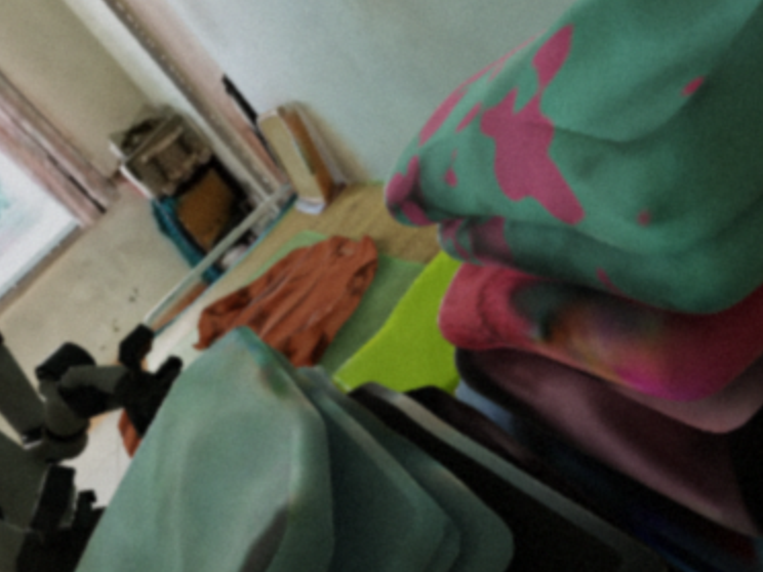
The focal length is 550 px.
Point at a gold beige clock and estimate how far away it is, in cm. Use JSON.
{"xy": [286, 124], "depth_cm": 153.2}
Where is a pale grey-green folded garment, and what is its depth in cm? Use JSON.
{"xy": [302, 521], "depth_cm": 17.3}
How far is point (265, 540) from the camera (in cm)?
18.1
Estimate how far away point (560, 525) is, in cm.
20.5
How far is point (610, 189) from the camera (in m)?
0.181
